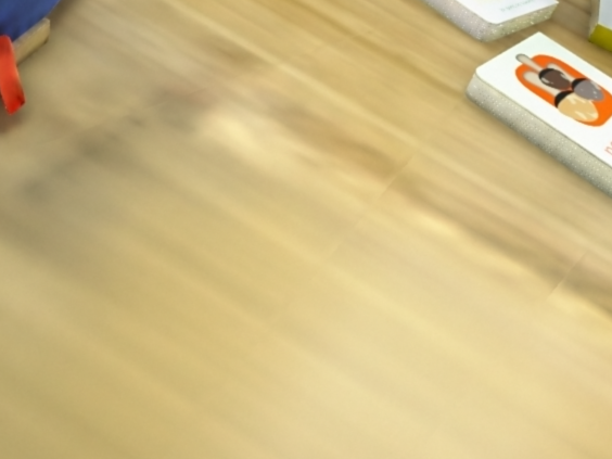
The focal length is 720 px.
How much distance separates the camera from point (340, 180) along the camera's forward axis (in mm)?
279

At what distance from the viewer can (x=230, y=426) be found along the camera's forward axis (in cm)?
19.6

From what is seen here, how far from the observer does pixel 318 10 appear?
1.211 ft

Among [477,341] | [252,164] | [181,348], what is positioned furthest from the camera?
[252,164]

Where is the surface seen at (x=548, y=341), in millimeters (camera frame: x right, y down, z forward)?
(85, 40, 248)

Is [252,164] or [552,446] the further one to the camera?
[252,164]

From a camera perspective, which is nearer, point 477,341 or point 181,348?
point 181,348

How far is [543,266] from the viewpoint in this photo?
0.28 metres

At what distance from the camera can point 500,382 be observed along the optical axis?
0.23 m

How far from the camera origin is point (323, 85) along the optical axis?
32.2cm

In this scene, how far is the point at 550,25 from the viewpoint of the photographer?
0.45 meters

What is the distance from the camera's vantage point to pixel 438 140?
1.040 ft

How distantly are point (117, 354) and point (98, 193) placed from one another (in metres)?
0.06

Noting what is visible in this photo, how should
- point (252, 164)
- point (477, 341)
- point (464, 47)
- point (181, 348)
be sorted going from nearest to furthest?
point (181, 348)
point (477, 341)
point (252, 164)
point (464, 47)

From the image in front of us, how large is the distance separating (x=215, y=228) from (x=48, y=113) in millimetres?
73

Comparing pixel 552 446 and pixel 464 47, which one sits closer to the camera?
pixel 552 446

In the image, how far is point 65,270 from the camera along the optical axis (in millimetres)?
217

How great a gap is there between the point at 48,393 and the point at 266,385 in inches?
2.16

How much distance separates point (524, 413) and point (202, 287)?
4.24 inches

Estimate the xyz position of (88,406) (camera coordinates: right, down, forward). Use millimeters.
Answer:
(-53, 44, 191)

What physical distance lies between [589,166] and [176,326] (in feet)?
0.69

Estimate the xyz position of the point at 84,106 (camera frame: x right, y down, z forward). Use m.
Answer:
(-0.078, -0.044, 0.268)

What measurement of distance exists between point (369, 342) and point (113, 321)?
0.247 feet
